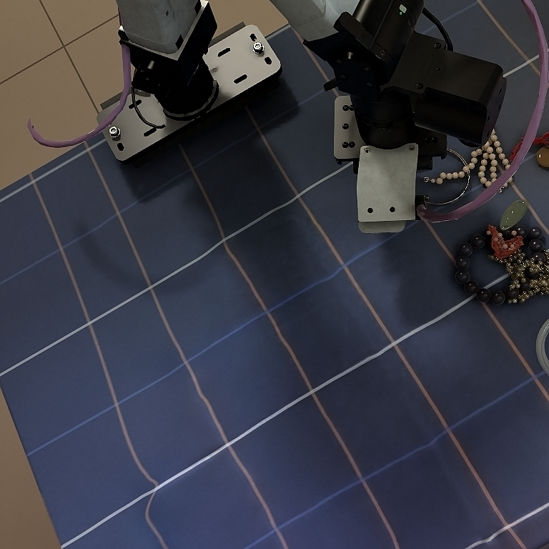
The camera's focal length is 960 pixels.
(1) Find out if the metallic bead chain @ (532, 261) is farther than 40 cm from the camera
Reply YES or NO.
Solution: YES
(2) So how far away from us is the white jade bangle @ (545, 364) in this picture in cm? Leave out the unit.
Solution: 86.9
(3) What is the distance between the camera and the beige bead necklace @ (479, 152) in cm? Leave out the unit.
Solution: 96.3
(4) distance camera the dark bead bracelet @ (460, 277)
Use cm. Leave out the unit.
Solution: 91.6
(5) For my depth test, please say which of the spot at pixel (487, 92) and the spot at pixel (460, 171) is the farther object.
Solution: spot at pixel (460, 171)
